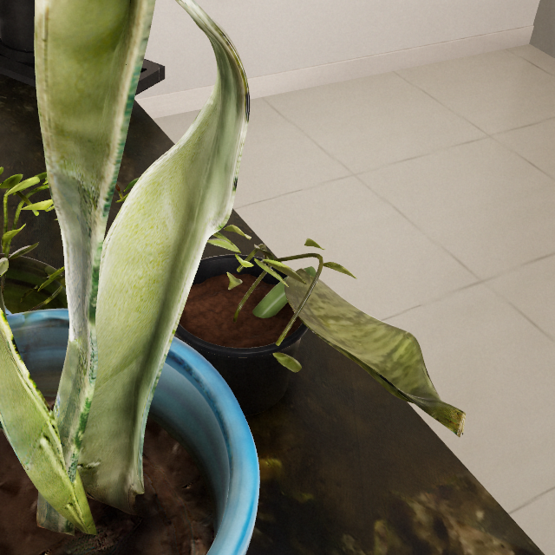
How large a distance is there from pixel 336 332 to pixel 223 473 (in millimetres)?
114

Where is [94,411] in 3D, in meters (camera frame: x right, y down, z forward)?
(-0.052, 0.038, 0.243)

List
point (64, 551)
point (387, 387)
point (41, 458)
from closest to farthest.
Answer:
point (41, 458), point (64, 551), point (387, 387)

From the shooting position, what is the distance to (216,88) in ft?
0.621

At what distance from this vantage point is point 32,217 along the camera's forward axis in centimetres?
57.9

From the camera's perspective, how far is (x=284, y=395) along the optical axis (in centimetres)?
47.1

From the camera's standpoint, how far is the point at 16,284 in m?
0.436

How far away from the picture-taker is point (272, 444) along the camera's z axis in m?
0.444

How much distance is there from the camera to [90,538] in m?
0.291

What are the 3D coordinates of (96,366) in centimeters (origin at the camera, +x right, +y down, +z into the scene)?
(-4.2, 2.1, 19.9)

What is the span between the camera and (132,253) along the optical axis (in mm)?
209

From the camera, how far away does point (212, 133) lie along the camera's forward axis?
0.622ft

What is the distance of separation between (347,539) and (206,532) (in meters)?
0.130

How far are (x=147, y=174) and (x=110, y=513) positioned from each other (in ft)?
0.475

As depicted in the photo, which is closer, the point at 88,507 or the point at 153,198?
the point at 153,198

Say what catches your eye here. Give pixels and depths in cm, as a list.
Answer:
- flower pot (263, 303): 45.0 cm

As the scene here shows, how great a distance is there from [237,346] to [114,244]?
0.747 ft

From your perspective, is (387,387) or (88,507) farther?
(387,387)
